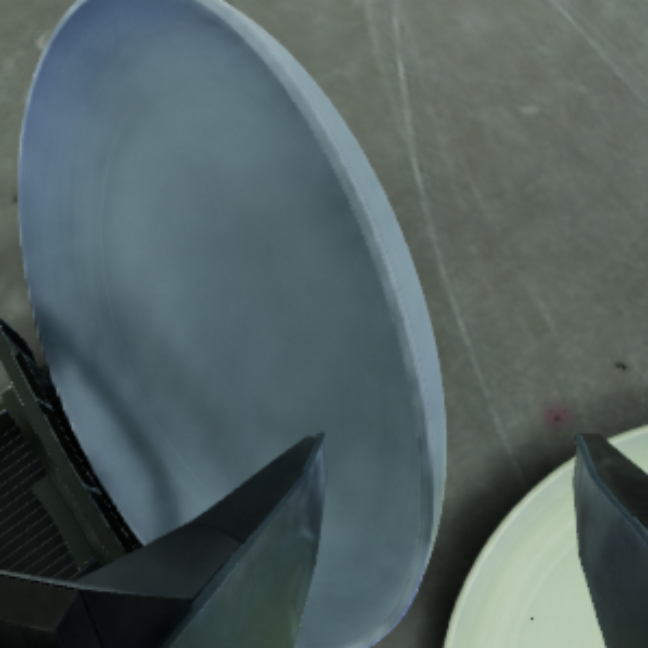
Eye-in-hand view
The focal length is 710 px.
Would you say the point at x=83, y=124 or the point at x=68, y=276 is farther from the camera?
The point at x=68, y=276 is farther.
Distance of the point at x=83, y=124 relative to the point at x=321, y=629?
approx 17.6 cm
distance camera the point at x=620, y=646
It's roughly 9.2 cm from the lens.
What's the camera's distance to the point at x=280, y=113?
Depth: 15.9 cm.
